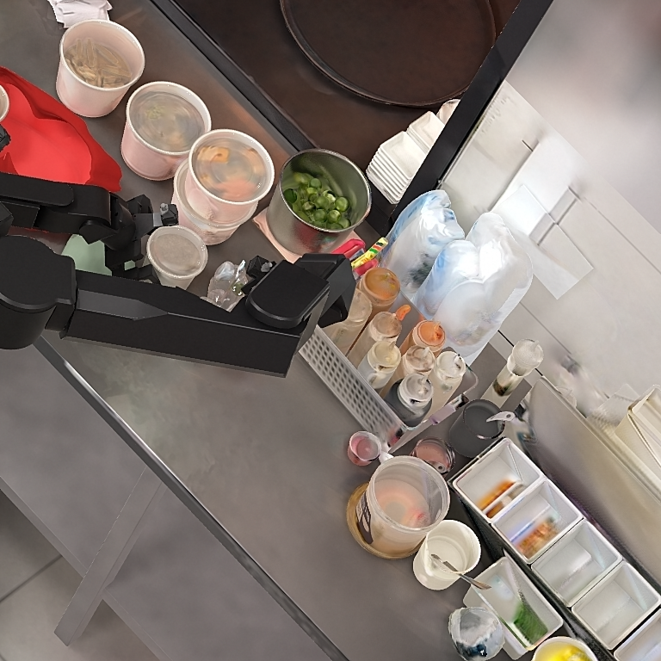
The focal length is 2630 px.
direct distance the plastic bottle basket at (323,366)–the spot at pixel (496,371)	0.32 m
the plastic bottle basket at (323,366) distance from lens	4.19 m
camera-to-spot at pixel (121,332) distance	3.59 m
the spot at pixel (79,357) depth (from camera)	4.11 m
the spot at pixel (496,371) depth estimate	4.34 m
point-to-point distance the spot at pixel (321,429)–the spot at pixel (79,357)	0.40 m
